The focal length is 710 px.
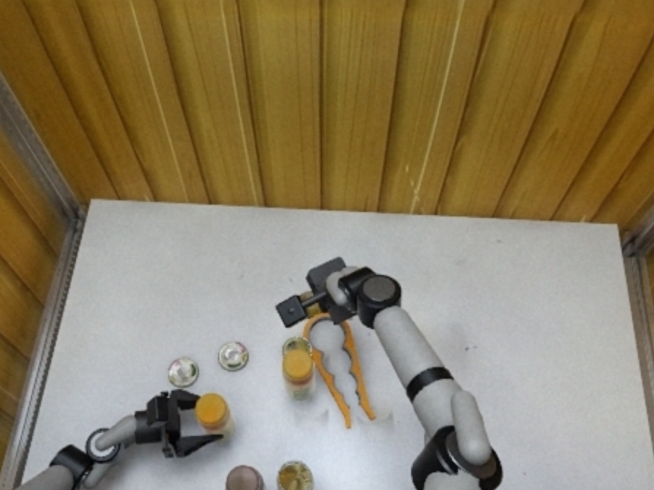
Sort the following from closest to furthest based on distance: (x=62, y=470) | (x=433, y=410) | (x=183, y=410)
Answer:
(x=433, y=410)
(x=62, y=470)
(x=183, y=410)

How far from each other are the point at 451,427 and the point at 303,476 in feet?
1.310

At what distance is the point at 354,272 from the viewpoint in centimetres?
107.8

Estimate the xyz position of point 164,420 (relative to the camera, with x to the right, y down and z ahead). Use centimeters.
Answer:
(-25.7, 28.0, 110.7)

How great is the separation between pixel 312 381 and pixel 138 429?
305mm

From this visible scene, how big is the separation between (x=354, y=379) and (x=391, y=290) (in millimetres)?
365

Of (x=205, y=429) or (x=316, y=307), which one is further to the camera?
(x=316, y=307)

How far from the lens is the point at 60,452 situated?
113.6 cm

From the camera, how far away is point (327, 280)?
1.127 metres

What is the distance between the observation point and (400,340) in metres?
0.952

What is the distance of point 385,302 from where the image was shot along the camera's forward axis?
3.274 feet

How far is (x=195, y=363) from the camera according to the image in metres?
1.322

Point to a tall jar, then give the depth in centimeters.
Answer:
[215,423], 114.4 centimeters

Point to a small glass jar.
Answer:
(299,486)

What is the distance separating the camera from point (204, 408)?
1.150m

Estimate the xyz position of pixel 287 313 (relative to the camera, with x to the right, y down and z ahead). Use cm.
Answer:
(-6.4, 11.3, 114.6)

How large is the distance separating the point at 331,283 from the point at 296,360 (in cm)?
17.1

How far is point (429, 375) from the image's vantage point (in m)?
0.904

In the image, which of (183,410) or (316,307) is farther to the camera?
(316,307)
